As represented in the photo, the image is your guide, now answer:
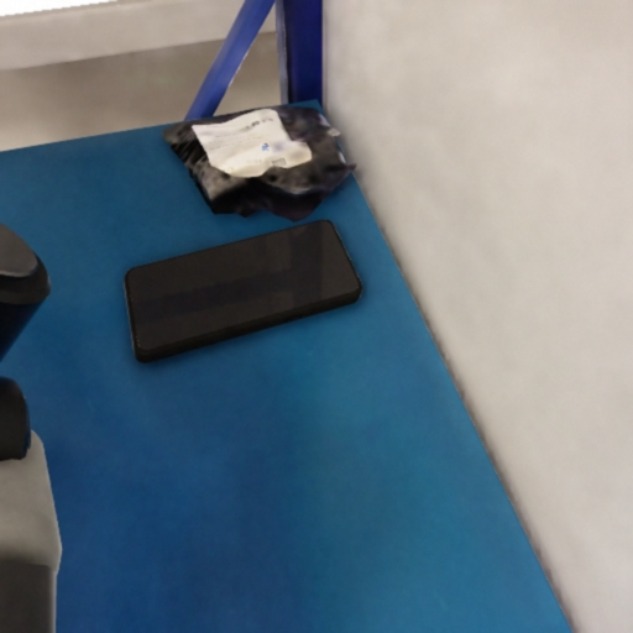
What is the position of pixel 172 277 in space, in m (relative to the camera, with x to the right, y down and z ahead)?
(-0.106, -0.029, 0.412)

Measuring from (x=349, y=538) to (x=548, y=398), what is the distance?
0.13 metres

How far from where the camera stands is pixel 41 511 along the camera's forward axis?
16.8cm

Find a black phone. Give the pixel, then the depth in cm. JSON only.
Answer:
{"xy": [239, 271], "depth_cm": 41.6}

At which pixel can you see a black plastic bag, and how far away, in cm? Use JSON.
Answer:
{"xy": [283, 179], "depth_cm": 43.7}

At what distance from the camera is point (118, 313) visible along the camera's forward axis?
0.41 metres

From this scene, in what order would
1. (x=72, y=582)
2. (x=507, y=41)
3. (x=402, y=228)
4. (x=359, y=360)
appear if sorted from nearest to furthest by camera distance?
1. (x=507, y=41)
2. (x=72, y=582)
3. (x=359, y=360)
4. (x=402, y=228)

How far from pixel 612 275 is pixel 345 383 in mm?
196

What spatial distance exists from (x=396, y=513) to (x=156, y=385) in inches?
6.81

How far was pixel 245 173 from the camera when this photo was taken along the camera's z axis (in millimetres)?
440

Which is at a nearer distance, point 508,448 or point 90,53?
point 508,448

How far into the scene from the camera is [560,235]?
23.1 cm

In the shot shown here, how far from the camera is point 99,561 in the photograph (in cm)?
30.6

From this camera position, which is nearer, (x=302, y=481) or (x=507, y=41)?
(x=507, y=41)

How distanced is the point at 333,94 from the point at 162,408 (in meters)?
0.33

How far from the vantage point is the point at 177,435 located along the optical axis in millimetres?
347

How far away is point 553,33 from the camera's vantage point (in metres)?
0.21

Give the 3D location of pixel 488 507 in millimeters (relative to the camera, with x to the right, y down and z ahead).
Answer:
(99, 110, 322)

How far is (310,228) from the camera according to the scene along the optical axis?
44.2 centimetres
